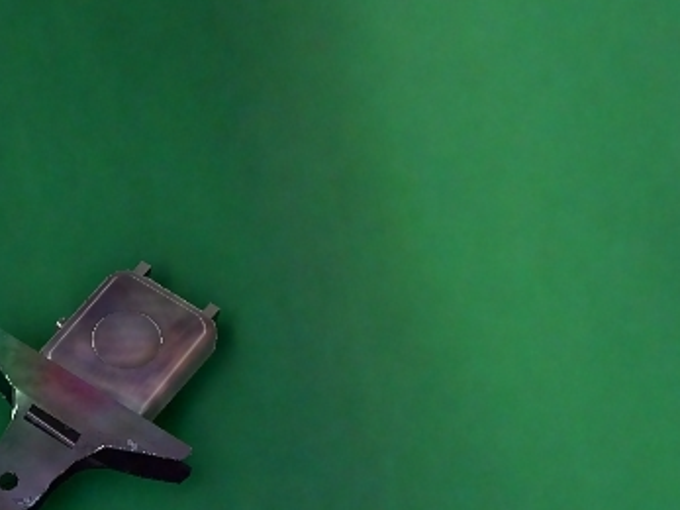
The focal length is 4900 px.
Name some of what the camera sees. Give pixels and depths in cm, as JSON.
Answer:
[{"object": "clip", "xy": [98, 428], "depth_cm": 136.4}]

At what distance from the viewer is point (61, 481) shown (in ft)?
4.479

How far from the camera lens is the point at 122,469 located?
1.372 m

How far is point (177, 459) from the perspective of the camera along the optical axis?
1.373m

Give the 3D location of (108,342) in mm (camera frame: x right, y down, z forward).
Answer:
(-65, 25, 1382)

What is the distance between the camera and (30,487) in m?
1.357

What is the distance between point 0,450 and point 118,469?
34 millimetres

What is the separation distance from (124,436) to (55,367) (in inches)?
1.19

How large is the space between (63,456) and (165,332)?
0.049 meters

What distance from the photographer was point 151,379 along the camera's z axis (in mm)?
1376

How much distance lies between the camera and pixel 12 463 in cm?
136.1

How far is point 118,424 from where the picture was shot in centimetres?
136.4

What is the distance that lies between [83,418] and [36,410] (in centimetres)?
1.4

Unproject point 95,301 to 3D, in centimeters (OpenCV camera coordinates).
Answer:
(-7.0, 1.3, 139.1)

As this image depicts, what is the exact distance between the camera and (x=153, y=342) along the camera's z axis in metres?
1.383
